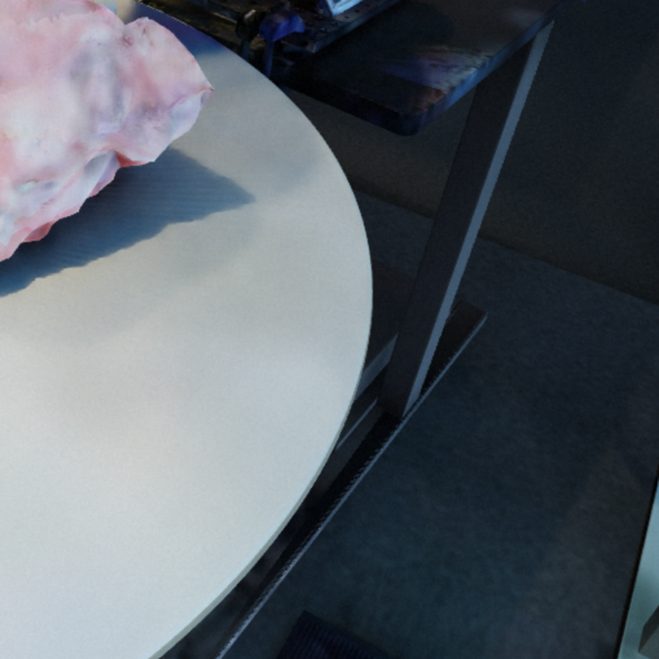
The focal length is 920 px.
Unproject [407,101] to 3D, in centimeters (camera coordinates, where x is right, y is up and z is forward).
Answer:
(8.2, 24.5, 99.5)

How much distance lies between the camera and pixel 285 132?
0.768 m

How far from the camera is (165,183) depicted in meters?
0.685

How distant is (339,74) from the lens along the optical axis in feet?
3.335

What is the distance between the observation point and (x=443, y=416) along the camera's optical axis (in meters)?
2.087

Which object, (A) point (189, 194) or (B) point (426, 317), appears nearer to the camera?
(A) point (189, 194)

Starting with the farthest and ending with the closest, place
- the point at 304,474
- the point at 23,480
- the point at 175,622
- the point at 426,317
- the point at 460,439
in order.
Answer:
1. the point at 460,439
2. the point at 426,317
3. the point at 304,474
4. the point at 23,480
5. the point at 175,622

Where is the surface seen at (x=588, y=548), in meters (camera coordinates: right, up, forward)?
(0.497, -0.425, 1.888)

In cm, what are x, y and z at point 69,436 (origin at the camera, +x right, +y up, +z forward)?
(-14.3, -5.9, 49.5)

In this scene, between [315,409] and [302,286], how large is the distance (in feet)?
0.363

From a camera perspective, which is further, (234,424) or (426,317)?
(426,317)

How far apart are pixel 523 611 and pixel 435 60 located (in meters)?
1.083

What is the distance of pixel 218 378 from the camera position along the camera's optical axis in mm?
548

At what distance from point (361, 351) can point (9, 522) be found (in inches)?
9.56

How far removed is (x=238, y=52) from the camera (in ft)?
3.396

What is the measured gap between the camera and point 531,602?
176.5cm

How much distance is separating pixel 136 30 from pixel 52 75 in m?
0.066

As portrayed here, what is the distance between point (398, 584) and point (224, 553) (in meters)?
1.331

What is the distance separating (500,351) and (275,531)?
1.864 m

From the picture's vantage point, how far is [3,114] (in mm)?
524

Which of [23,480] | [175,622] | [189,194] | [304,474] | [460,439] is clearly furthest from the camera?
[460,439]

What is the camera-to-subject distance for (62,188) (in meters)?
0.564
